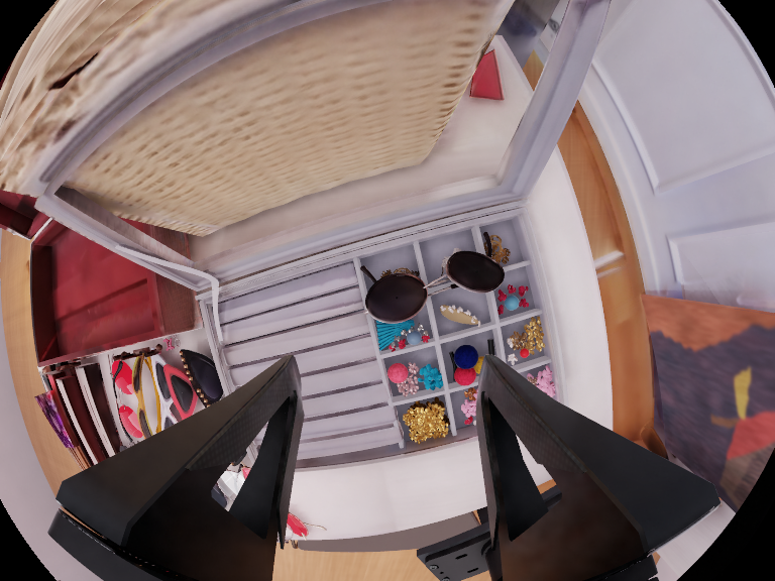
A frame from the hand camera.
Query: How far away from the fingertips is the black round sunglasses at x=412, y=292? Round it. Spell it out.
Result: Fifteen centimetres.
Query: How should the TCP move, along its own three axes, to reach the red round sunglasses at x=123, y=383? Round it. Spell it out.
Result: Thirty-six centimetres to the left, eighteen centimetres down, twelve centimetres forward.
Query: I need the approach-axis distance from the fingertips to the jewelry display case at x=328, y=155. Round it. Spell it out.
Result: Ten centimetres.
